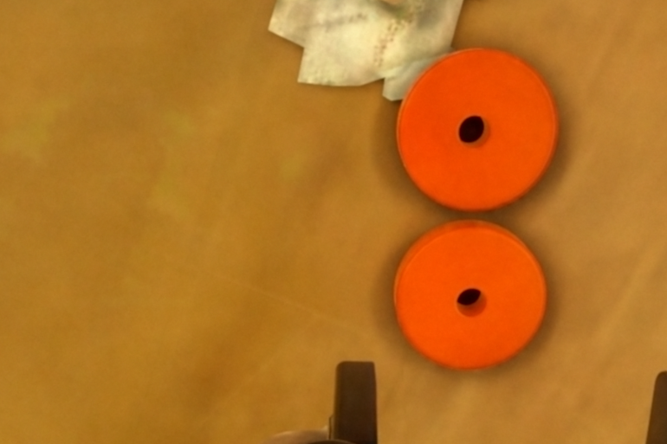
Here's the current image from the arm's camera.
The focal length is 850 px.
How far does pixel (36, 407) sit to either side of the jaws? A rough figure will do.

Close to 0.12 m left.

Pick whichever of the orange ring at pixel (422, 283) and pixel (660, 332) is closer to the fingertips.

Closest is the orange ring at pixel (422, 283).

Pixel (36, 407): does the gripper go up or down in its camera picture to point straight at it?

Down, toward pixel (36, 407).

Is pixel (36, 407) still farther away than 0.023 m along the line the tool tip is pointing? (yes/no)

Yes

